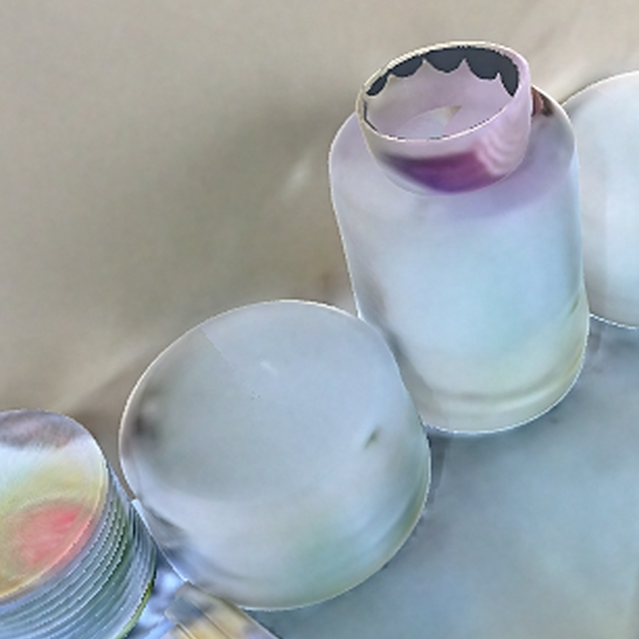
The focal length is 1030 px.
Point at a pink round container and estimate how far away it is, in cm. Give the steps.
Location: (400, 159)
Edges: (368, 149), (534, 89)
Apparent span = √((534 - 368)² + (149 - 89)²) = 177 px
True span ≈ 9.5 cm
Depth = focal length × true span / apparent span = 1030 × 9.5 / 177 = 55.3 cm
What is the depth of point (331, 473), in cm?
56.7
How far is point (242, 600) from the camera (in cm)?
61.2
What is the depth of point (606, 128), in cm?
72.1
